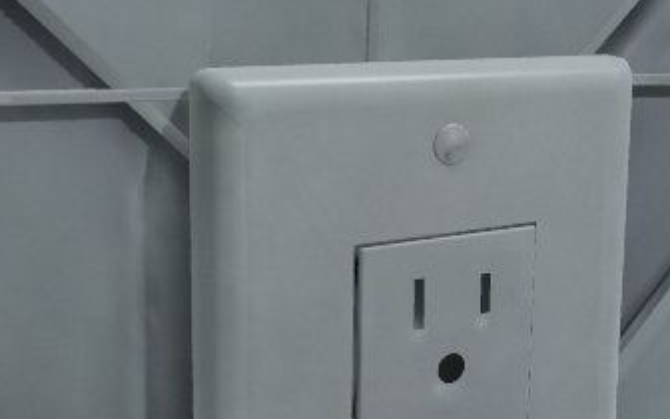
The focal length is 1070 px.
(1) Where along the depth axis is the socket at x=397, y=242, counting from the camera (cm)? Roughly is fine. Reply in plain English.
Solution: I'd say 17 centimetres.
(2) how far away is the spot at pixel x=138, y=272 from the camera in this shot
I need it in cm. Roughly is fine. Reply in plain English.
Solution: Estimated at 17 centimetres.
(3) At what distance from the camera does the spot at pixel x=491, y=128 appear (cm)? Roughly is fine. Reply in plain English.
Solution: It's roughly 17 centimetres from the lens.
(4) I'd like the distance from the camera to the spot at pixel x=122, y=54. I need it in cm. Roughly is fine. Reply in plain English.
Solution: That's 16 centimetres.
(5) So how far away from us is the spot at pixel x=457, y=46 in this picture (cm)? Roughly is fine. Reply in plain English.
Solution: The spot at pixel x=457, y=46 sits about 18 centimetres away.
